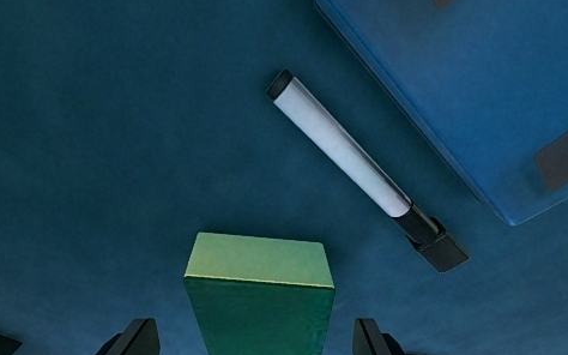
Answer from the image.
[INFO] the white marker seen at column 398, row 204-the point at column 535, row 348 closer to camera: the white marker seen at column 398, row 204
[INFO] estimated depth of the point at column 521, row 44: 5.9 cm
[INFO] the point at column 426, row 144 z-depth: 9.5 cm
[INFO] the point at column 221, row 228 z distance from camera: 11.5 cm
